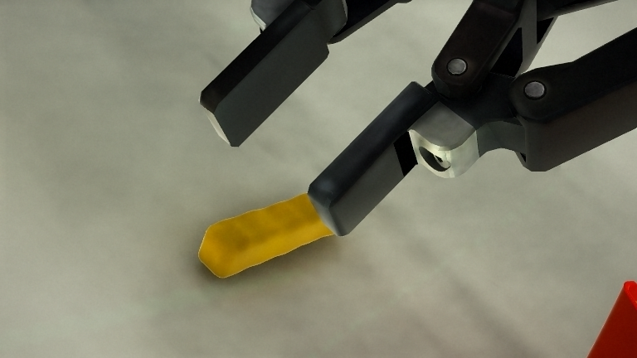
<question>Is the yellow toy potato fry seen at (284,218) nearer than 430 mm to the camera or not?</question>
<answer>yes</answer>
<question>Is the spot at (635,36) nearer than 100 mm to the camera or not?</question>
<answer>no</answer>
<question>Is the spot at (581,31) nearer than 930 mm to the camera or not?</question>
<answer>yes</answer>
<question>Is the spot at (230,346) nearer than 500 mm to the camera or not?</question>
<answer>yes</answer>
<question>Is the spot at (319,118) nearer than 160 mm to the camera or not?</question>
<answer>no</answer>
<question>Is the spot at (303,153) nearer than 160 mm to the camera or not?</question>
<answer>no</answer>
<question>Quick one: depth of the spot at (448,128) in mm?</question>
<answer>236 mm</answer>
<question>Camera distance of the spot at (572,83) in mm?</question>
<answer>229 mm</answer>
